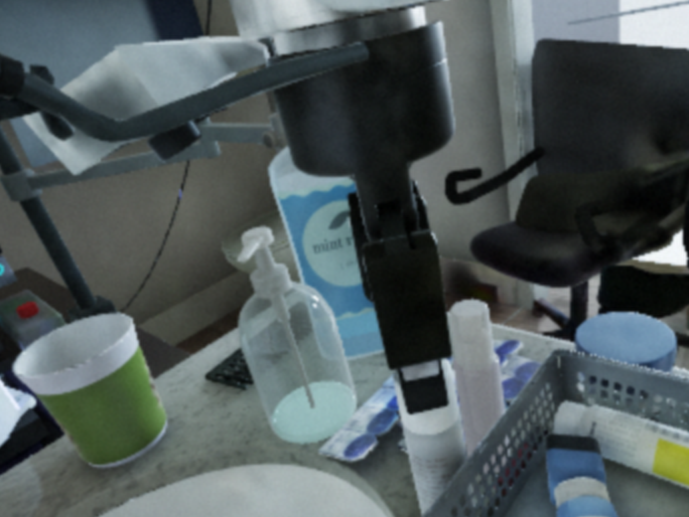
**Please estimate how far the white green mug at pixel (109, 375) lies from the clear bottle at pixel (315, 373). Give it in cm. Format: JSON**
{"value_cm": 16.5}

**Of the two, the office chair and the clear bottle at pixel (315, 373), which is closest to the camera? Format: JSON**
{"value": "clear bottle"}

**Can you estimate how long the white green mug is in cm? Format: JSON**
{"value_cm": 13.0}

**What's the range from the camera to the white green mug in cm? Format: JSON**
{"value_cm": 42.5}

